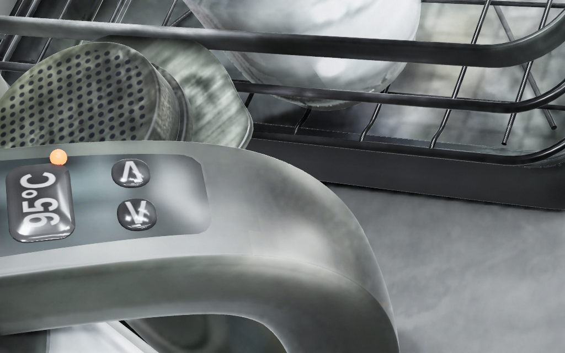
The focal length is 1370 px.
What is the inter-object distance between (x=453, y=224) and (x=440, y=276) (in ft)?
0.07

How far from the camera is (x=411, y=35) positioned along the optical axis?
0.50 meters

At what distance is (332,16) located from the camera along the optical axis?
46.7 centimetres

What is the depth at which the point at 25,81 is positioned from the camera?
18.10 inches

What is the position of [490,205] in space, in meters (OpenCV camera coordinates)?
(0.080, 0.011, 0.528)

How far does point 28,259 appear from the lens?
0.988 feet

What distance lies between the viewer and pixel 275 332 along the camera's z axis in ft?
1.15

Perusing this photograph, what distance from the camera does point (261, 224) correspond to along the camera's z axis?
12.58 inches

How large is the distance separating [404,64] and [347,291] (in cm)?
20.2

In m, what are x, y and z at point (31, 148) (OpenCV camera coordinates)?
(-0.059, -0.007, 0.323)

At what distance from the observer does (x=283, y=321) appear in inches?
13.43

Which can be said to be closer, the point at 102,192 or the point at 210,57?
the point at 102,192

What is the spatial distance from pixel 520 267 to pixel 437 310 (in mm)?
34

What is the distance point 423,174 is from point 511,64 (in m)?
0.12

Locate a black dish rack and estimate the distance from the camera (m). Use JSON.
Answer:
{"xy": [324, 44], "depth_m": 0.438}

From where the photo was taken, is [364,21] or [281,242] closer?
[281,242]

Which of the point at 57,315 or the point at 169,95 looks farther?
the point at 169,95

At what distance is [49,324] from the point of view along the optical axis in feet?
1.05
